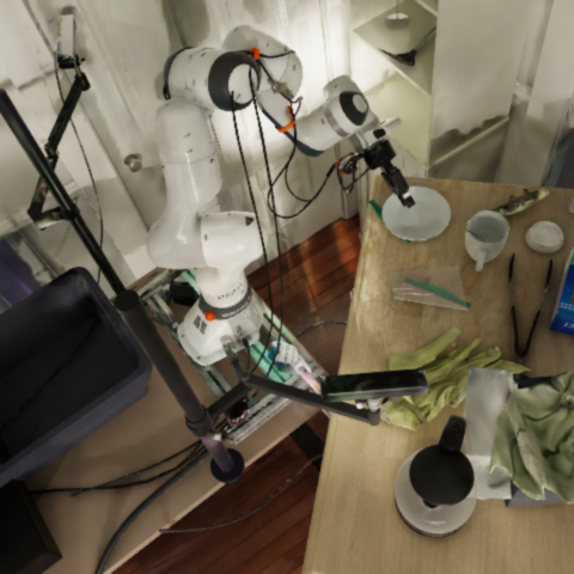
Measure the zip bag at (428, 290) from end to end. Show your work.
Physical span ≈ 16.5 cm
Opposite edges: (393, 294), (462, 288)
Apparent span = √((462 − 393)² + (294 − 288)²) = 69 px
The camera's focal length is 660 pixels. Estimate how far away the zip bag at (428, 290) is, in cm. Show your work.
Depth = focal length × physical span / apparent span = 660 × 16.5 / 69 = 157.8 cm
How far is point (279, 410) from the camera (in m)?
1.561
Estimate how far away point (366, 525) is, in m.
1.342
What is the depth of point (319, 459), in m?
2.222
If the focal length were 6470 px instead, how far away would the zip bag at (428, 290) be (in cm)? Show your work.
Depth = focal length × physical span / apparent span = 6470 × 16.5 / 69 = 1547.2 cm
